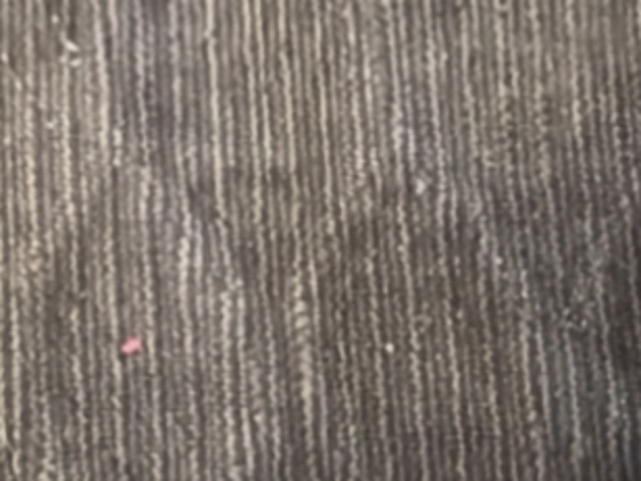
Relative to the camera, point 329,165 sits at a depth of 36.3 centimetres.
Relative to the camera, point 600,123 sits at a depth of 37.3 centimetres.
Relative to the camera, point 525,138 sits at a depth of 37.1 centimetres.
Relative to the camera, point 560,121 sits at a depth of 37.3 centimetres.
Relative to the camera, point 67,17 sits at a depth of 36.3 centimetres.
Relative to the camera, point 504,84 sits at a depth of 37.3 centimetres.
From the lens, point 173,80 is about 36.0 centimetres away.
